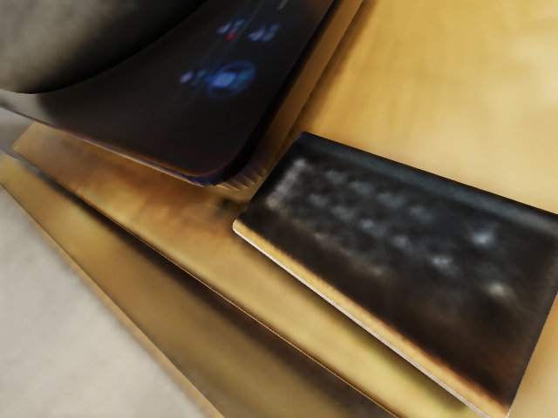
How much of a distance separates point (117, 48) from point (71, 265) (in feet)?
0.408

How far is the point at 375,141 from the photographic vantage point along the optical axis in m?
0.107

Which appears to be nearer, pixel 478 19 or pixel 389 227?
pixel 389 227

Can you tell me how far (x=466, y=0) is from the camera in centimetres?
12.6

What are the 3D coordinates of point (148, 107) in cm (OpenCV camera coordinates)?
(-6.5, -5.1, 10.6)

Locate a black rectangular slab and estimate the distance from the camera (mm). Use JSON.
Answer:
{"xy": [459, 283], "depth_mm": 60}

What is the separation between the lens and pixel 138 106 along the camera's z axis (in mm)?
110

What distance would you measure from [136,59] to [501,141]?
202mm

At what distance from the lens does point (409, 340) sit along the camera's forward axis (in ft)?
0.191

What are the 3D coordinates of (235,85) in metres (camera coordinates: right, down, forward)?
(-0.018, -0.052, 0.090)

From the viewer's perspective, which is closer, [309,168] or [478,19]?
[309,168]

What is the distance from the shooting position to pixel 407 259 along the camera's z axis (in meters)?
0.066

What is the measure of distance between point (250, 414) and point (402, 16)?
20.9cm

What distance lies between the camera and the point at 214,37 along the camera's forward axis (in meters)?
0.115

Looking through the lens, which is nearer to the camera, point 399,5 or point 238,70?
point 238,70

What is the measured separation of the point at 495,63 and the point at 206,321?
0.175 metres

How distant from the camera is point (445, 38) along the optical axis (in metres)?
0.119

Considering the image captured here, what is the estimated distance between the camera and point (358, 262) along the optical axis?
0.230 feet
